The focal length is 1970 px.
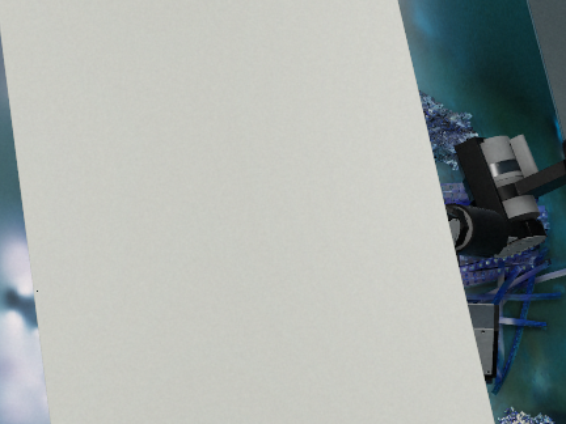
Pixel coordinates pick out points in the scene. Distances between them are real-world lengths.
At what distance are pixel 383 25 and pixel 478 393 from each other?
42.7 centimetres

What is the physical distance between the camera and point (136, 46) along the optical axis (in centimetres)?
212.7

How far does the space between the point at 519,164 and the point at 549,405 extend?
322 millimetres

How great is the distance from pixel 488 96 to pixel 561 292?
0.32 meters

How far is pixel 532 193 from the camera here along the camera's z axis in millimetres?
2571

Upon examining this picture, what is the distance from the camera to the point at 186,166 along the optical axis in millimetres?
2065

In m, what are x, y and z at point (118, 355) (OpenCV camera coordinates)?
(-0.164, 0.143, 1.985)

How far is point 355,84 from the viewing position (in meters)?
2.09

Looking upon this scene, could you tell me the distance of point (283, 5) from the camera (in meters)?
2.13

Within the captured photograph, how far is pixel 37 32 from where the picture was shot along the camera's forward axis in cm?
214.2

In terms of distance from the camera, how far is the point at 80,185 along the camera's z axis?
2.06 m

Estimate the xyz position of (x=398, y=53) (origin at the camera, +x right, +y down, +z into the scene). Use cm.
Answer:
(12.4, -17.0, 210.2)

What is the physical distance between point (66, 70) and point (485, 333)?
600mm

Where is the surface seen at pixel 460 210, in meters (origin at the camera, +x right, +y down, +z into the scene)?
(0.214, -0.002, 2.380)

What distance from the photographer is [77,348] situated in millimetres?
1990

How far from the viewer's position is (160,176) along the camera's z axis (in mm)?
2062
